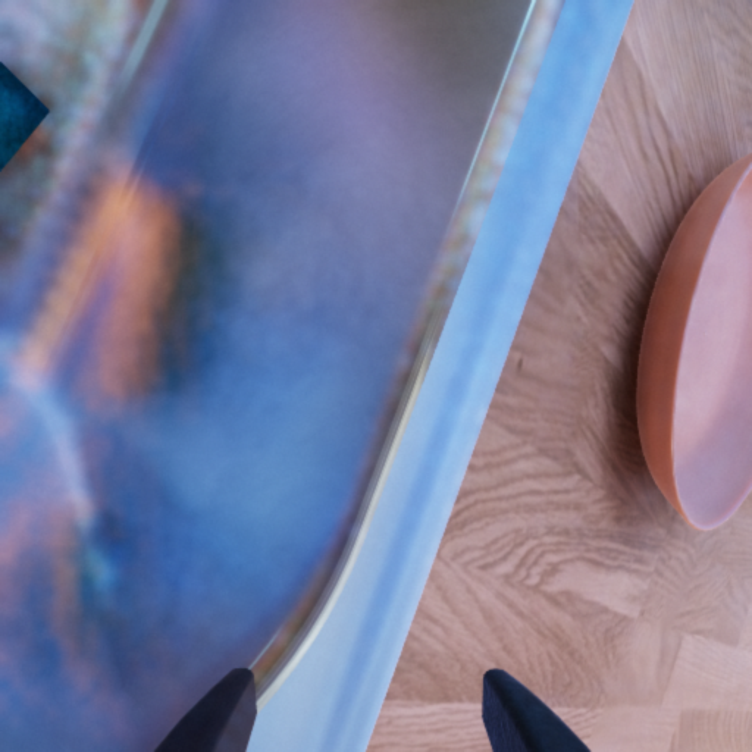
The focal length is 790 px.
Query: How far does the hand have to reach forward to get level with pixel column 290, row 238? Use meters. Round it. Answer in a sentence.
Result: Counting only the direction the gripper points, pixel column 290, row 238 is ahead of the jaw tips by 0.12 meters.
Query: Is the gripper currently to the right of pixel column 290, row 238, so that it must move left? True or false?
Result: true
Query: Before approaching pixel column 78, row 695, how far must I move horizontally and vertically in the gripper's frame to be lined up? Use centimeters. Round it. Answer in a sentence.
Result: It's 7 centimeters to the left and 2 centimeters down in the gripper's frame.
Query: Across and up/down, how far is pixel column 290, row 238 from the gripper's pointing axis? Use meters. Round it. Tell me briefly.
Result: Move 0.03 meters to the left and 0.09 meters up.
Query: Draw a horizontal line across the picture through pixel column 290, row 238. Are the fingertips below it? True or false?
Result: True.
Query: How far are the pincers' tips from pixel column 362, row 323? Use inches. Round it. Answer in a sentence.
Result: The separation between the fingertips and pixel column 362, row 323 measures 4 inches.
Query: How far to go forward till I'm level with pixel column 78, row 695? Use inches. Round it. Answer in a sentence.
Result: Ignoring sideways offset, pixel column 78, row 695 is ahead of the fingertips along the gripper's axis by 1 inch.
